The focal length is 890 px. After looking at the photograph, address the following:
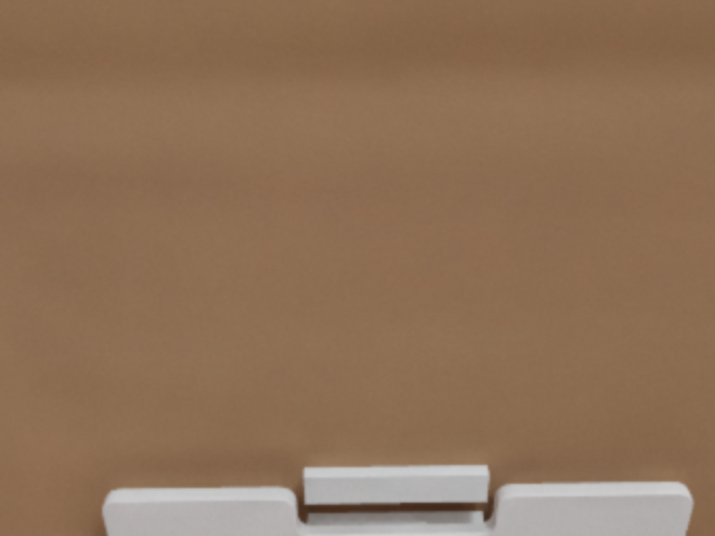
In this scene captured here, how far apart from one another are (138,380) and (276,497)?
18 mm

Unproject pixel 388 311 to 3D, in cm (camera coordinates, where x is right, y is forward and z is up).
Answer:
(0.3, 7.9, -0.4)

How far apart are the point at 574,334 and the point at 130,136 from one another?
4.2 centimetres

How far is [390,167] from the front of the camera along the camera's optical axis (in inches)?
2.88

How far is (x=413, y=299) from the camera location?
0.079m

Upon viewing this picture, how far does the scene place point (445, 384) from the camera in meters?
0.083

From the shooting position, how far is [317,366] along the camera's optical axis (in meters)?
0.082

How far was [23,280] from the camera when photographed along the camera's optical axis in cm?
7.8

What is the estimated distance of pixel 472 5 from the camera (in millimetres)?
68

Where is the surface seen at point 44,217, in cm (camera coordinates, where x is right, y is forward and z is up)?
(-2.6, 7.5, 0.4)

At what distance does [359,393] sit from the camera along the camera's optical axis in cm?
8.3

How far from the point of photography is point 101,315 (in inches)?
3.12

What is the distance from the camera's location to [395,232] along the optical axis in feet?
0.248

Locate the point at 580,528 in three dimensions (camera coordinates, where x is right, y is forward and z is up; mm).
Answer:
(22, 87, -26)

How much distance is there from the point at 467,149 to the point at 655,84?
15 mm
